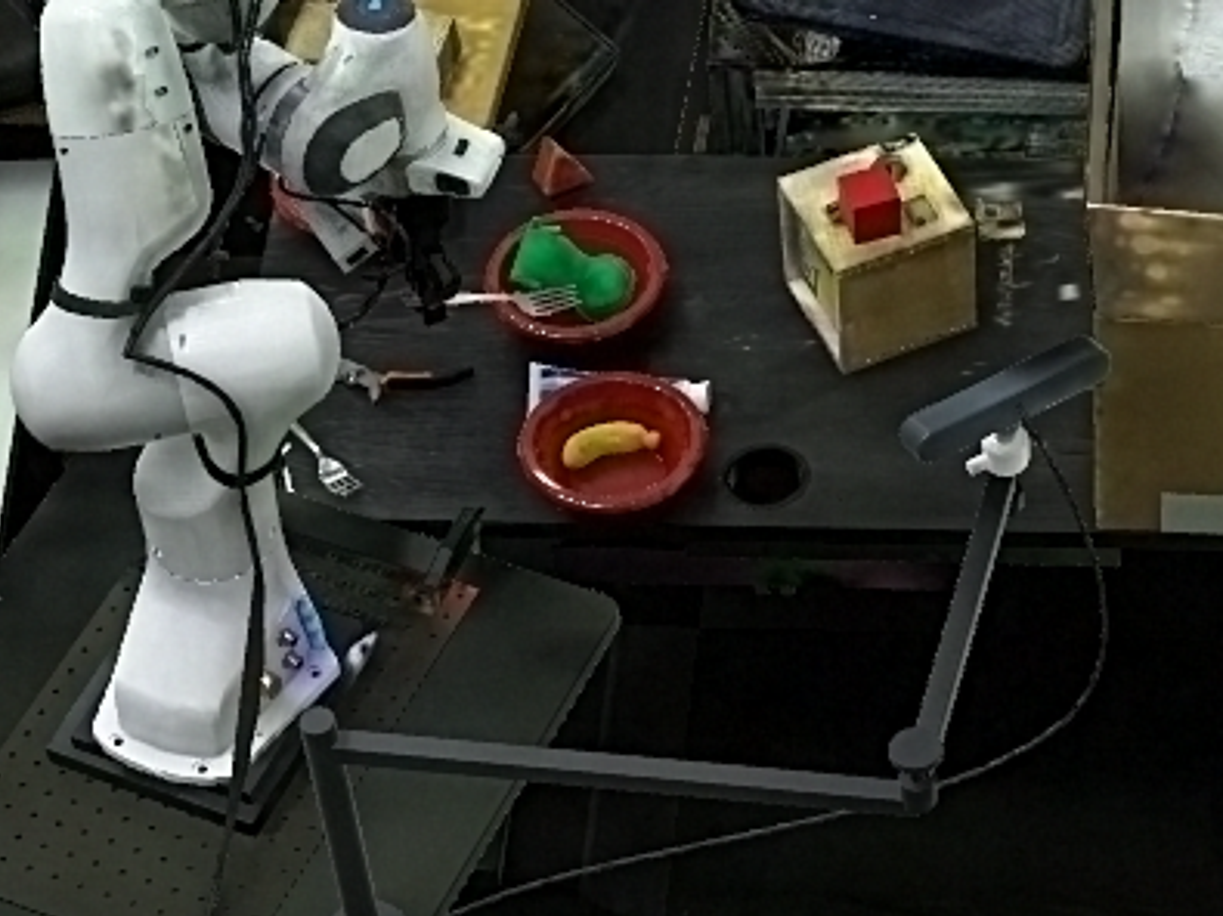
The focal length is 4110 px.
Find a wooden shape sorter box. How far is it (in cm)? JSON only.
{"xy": [927, 289], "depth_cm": 391.5}
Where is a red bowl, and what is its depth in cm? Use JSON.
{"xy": [589, 406], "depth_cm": 390.8}
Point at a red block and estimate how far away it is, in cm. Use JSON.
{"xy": [871, 211], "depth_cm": 383.2}
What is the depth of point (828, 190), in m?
3.91
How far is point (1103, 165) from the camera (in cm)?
371.0
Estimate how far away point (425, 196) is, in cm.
364.1
